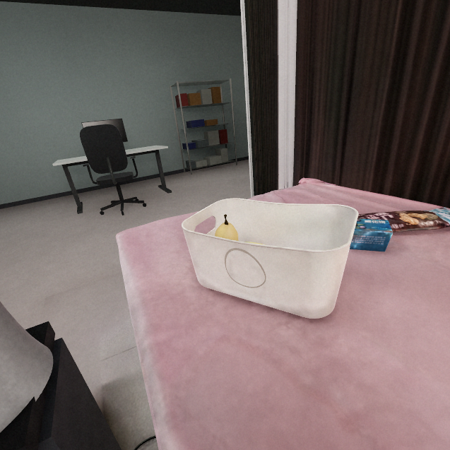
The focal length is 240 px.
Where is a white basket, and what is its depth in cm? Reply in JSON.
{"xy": [306, 259], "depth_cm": 27.1}
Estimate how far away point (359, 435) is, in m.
0.201
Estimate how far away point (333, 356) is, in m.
0.269
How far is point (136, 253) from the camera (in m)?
0.547
